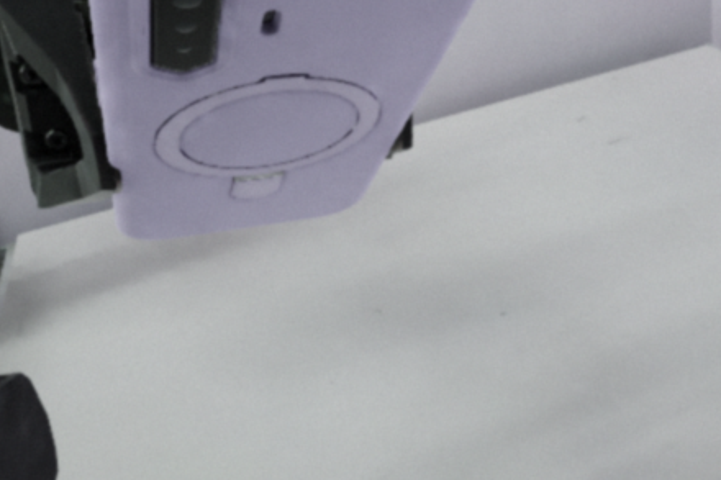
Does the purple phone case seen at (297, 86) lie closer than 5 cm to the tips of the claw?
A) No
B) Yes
A) No
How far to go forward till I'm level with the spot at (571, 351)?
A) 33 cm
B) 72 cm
A) 33 cm
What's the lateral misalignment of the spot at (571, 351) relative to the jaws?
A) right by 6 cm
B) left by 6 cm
A) right by 6 cm
